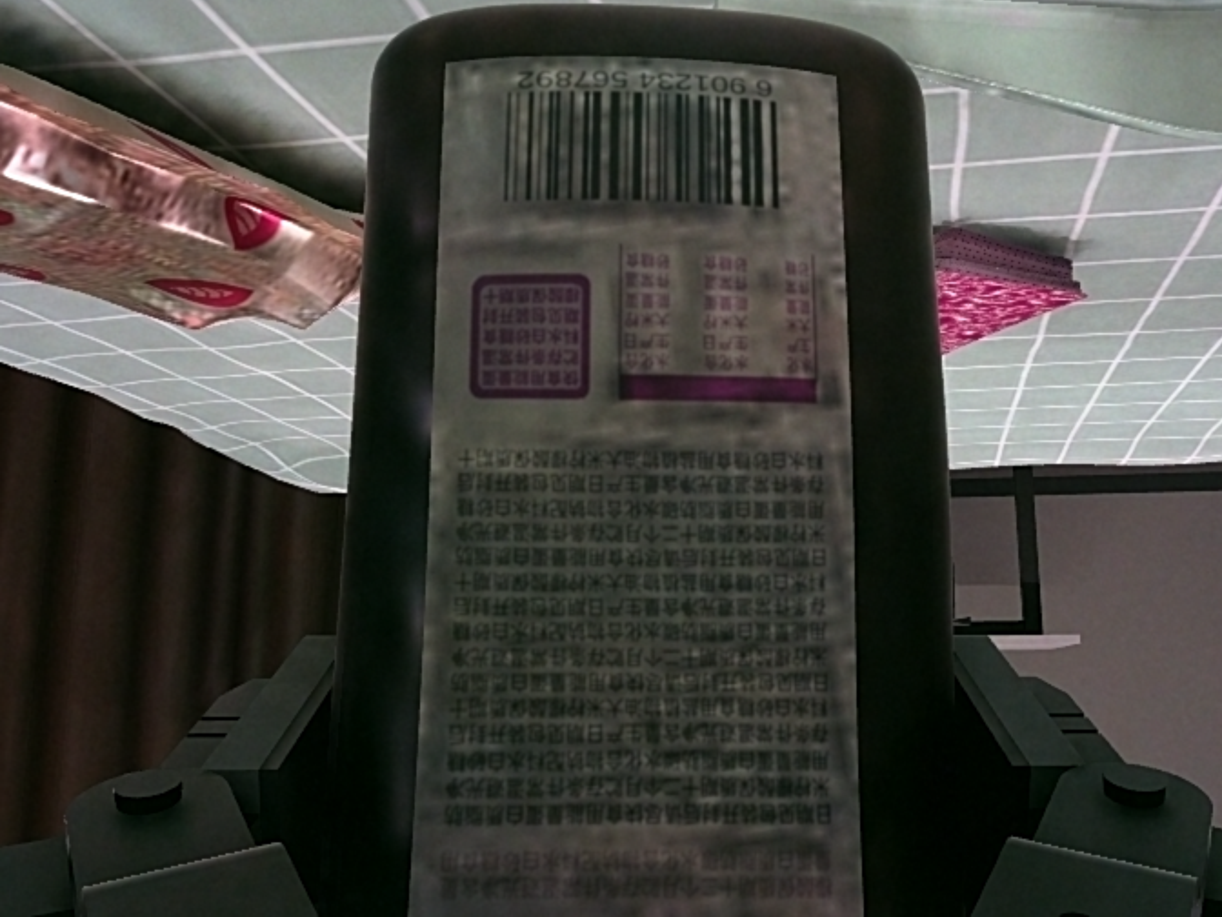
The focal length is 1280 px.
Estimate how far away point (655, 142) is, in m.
0.130
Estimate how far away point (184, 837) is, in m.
0.095
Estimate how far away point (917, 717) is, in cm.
12.2
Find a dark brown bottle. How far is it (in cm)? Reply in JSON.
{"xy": [533, 661], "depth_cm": 12.0}
